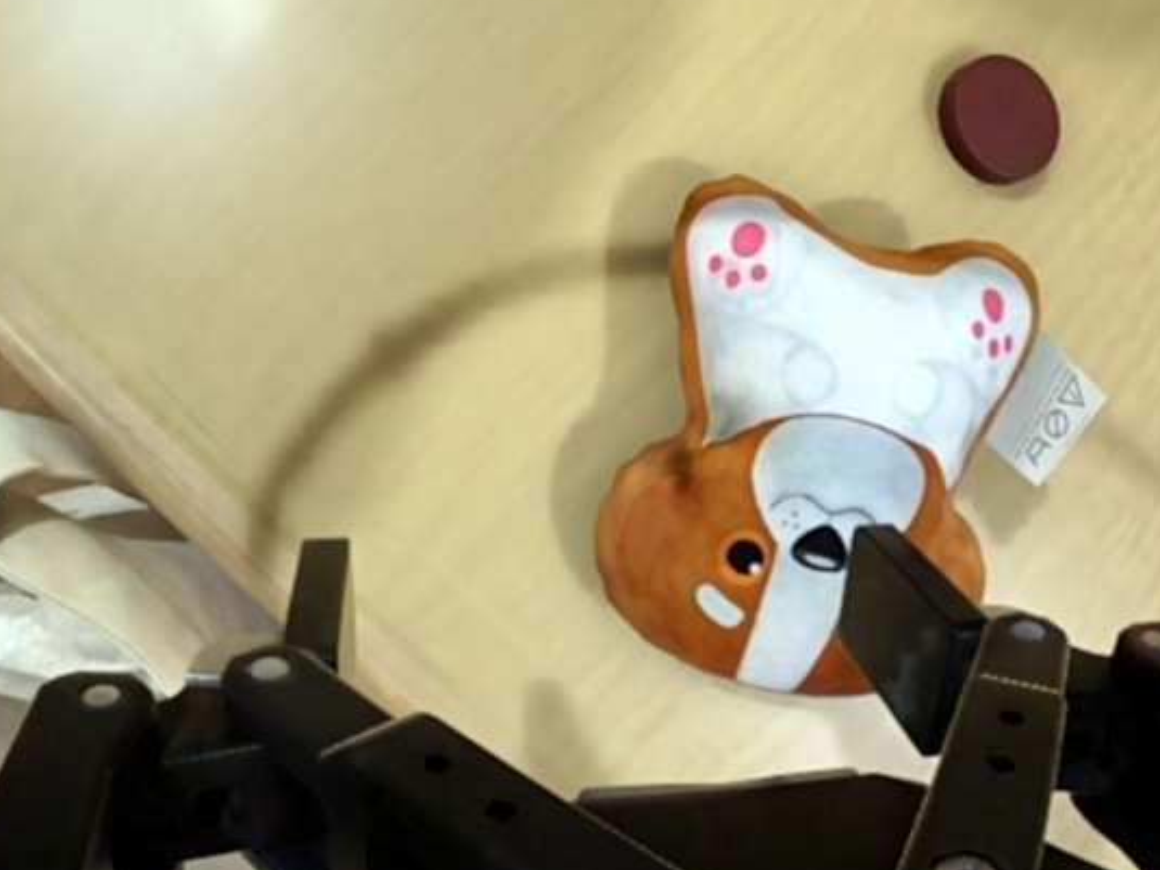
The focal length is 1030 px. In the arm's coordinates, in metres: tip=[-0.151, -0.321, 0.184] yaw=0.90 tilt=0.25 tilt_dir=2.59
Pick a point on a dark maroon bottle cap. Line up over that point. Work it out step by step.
Dark maroon bottle cap: at (1009, 142)
Going straight down, the gripper lands at: (531, 484)
Offset right in the picture ≈ 0.146 m
Offset up in the picture ≈ 0.102 m
Picture right, in the arm's axes = (cos(yaw), sin(yaw)) = (cos(0.90), sin(0.90)) = (0.622, 0.783)
Picture up, in the arm's axes = (-sin(yaw), cos(yaw)) = (-0.783, 0.622)
Move = offset right × picture right + offset up × picture up = 0.146 × (0.622, 0.783) + 0.102 × (-0.783, 0.622) = (0.011, 0.178) m
New position = tip + move = (-0.151, -0.321) + (0.011, 0.178) = (-0.140, -0.143) m
Distance to move = √(0.011² + 0.178²) = 0.178 m
Lined up already (within 0.02 m)? 0.178 ≥ 0.02, so no
